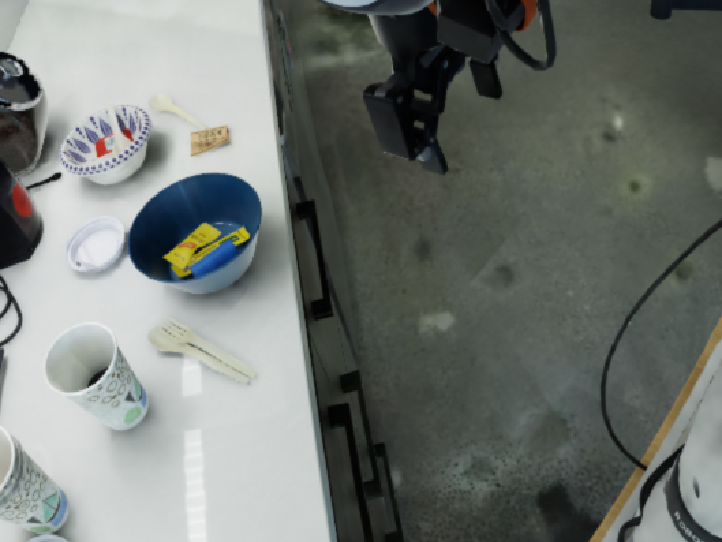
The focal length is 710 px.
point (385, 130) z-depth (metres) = 0.49
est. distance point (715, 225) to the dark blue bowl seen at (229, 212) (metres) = 0.61
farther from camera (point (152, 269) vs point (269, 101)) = point (269, 101)
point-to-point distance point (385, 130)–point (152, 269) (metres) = 0.47
